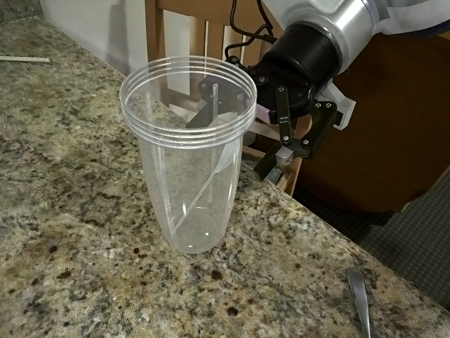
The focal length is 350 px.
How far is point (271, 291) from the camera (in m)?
0.358
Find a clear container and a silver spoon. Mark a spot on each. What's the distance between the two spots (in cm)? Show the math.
Clear container: at (183, 113), depth ≈ 34.0 cm
Silver spoon: at (361, 295), depth ≈ 35.0 cm
Offset in the image plane ≈ 25.1 cm
Depth offset = 35.0 − 34.0 = 1.0 cm
Total distance = √(offset in the image plane² + depth offset²) = √(25.1² + 1.0²) = 25.1 cm
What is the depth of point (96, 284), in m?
0.352
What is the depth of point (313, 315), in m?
0.343
